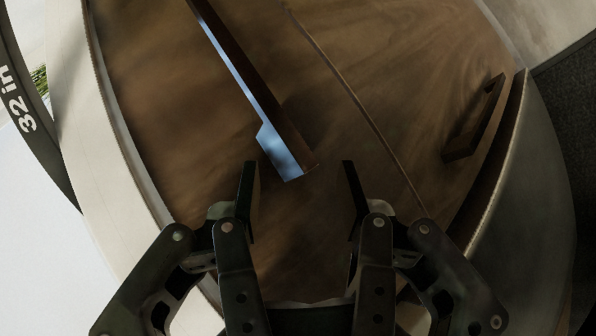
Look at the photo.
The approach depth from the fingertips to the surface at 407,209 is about 1.0 cm.
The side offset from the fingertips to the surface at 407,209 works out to 8.8 cm to the right.
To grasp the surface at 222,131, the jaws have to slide left.
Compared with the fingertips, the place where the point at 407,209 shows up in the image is lower.
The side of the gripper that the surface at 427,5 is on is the right.
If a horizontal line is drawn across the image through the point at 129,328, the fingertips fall above it.
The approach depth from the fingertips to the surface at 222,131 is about 2.6 cm.
